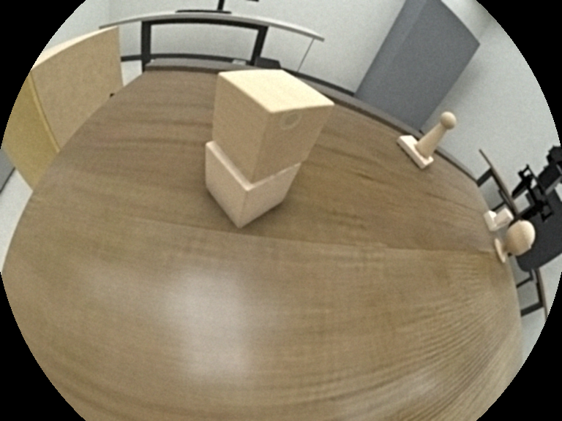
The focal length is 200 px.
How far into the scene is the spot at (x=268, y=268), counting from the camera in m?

about 0.080 metres

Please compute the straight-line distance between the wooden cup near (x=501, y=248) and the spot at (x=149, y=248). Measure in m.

about 0.411 metres

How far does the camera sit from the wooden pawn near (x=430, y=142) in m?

about 0.169 metres

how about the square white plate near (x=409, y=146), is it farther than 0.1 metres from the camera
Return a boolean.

true

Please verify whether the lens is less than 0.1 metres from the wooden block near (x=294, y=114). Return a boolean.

true

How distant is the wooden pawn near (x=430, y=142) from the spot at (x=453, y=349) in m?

about 0.203 metres

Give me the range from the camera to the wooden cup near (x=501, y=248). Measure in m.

about 0.164 metres

